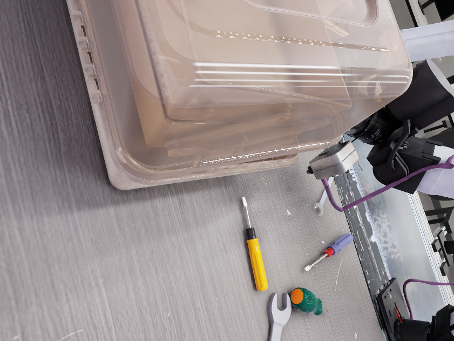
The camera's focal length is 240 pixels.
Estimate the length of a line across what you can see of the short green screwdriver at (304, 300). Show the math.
Real size ~ 6.2 cm
Opposite edges: (292, 290), (320, 314)
Apparent size = sqrt((320 - 292)**2 + (314 - 290)**2) = 37 px
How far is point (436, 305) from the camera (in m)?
0.80
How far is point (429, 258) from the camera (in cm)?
86.9
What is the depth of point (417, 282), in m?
0.74
